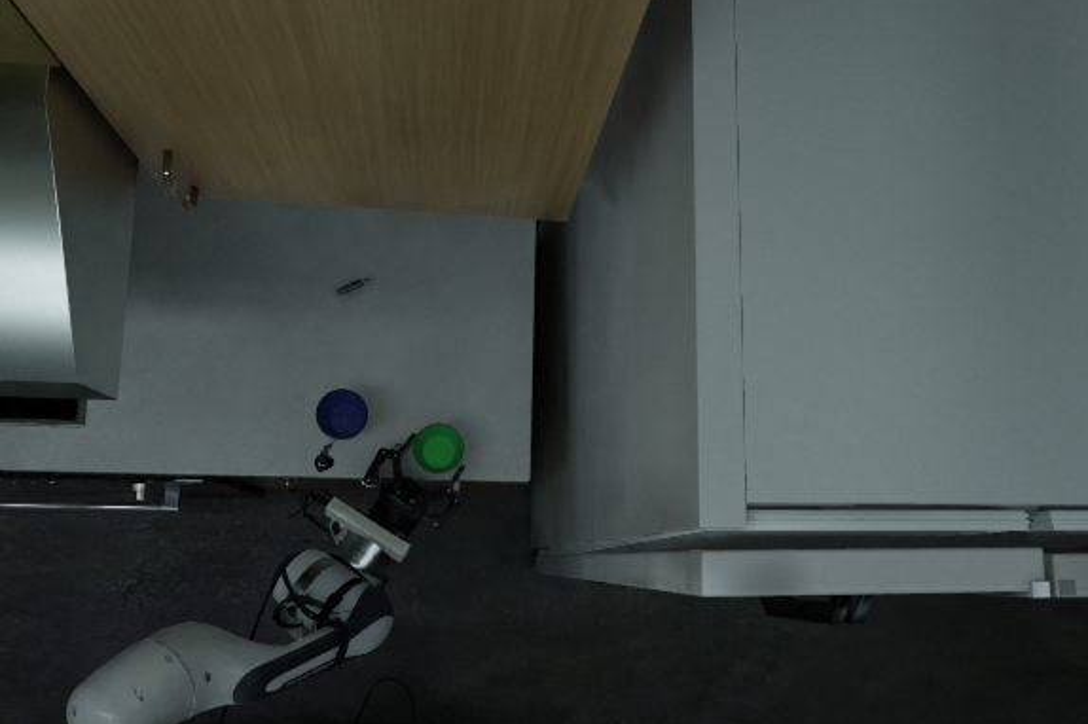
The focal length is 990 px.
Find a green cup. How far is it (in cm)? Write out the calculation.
Position in the image: (435, 446)
Edge pixels: (420, 466), (456, 430)
Size in the image = √((456 - 420)² + (466 - 430)²) = 51 px
Real size ≈ 8.4 cm
Distance = focal length · real size / size in the image = 990 · 8.4 / 51 = 163.1 cm
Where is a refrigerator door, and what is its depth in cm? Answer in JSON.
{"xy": [713, 563], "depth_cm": 80.5}
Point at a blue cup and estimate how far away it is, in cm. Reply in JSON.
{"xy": [328, 423], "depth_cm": 157.2}
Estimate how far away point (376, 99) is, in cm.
86.7
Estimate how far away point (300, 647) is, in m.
1.276
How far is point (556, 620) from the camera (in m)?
2.450
